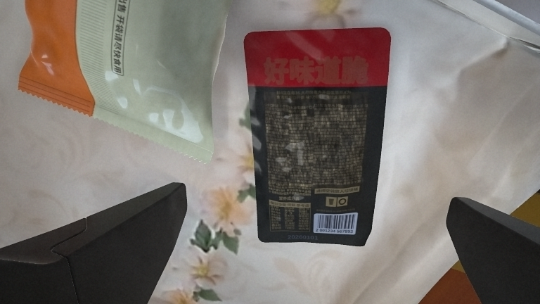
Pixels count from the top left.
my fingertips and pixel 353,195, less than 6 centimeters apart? no
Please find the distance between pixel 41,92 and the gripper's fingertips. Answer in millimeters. around 166 millimeters
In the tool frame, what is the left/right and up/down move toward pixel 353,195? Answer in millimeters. 31 millimeters right, then 45 millimeters down
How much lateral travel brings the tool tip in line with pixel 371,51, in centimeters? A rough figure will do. 3 centimeters right
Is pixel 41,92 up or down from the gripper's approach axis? up
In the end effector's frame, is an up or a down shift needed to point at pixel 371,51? up
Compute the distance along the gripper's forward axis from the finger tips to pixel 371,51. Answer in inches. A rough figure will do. around 3 inches
